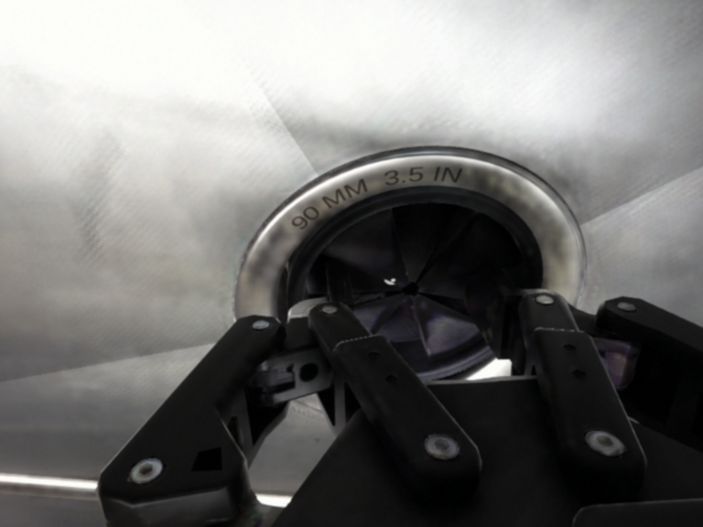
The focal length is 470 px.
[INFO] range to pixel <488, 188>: 13.6 cm
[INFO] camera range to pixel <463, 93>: 11.9 cm
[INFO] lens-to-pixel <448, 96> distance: 11.9 cm
